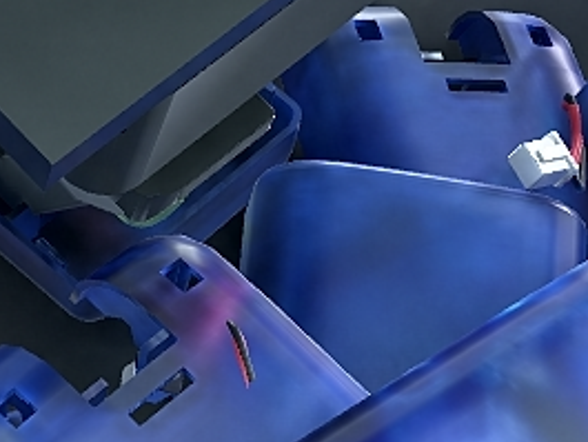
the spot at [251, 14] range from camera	0.306 metres
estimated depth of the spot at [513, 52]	0.416 metres
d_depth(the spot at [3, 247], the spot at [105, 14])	0.092 metres
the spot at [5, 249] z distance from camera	0.393 metres
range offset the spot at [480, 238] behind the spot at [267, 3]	0.064 metres
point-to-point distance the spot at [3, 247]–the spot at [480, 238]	0.065 metres
